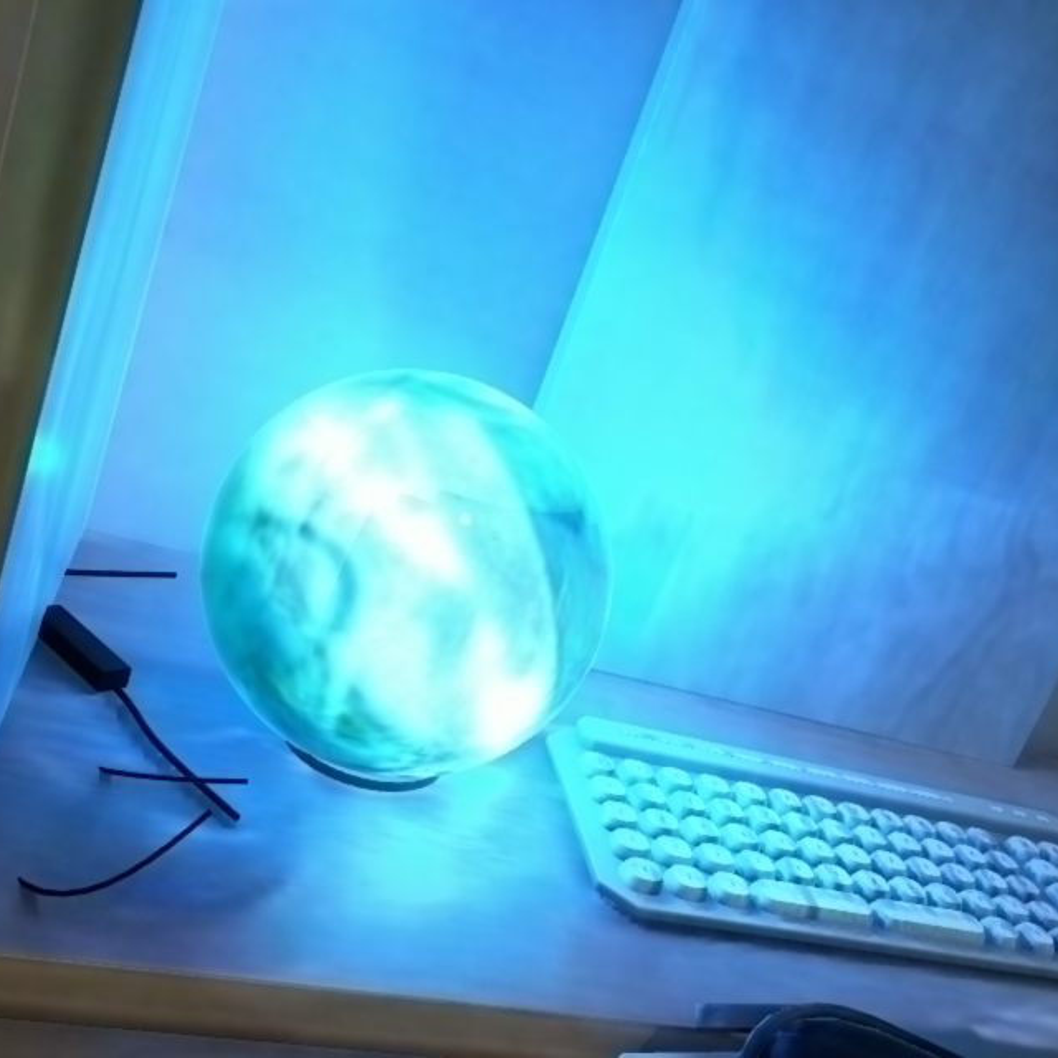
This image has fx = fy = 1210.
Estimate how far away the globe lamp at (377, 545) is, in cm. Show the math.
Physical size ≈ 13.5 cm
Edges: (260, 428), (551, 719)
Size in pixels = √((551 - 260)² + (719 - 428)²) = 412 px
Depth = focal length × physical size / size in pixels = 1210 × 13.5 / 412 = 39.6 cm
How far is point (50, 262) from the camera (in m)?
0.244
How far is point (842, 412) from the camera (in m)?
0.557
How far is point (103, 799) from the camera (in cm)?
35.8
